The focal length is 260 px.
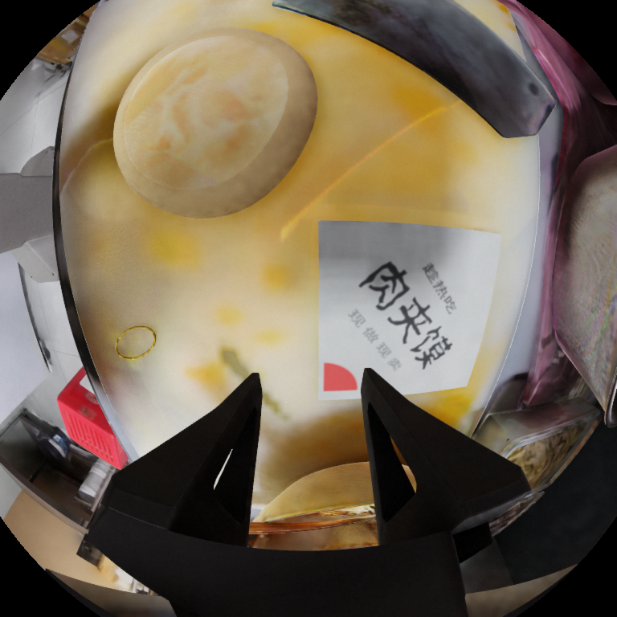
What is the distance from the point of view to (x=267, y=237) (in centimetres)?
13.6

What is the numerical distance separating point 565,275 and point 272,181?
0.743 ft

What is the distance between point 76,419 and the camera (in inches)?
23.59

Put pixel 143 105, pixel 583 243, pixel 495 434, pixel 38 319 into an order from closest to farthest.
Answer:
1. pixel 143 105
2. pixel 583 243
3. pixel 495 434
4. pixel 38 319

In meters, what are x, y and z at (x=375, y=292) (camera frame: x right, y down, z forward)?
(0.039, -0.010, 0.146)

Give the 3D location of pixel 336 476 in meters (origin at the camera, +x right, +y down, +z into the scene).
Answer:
(0.022, 0.135, 0.174)

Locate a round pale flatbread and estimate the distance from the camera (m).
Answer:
(180, 130), 0.091 m

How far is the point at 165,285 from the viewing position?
5.71 inches

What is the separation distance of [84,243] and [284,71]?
170 millimetres

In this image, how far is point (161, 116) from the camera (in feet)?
0.284

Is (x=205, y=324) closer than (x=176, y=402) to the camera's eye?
Yes

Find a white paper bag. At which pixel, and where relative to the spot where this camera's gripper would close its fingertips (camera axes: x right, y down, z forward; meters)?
(426, 339), offset (0.077, -0.011, 0.049)

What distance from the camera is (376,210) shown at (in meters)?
0.130

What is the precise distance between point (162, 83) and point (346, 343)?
185 millimetres

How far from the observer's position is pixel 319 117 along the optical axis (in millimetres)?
110

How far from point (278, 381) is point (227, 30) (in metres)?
0.218

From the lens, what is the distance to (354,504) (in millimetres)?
130

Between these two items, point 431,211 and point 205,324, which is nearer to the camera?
point 431,211

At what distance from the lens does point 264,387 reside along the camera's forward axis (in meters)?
0.174
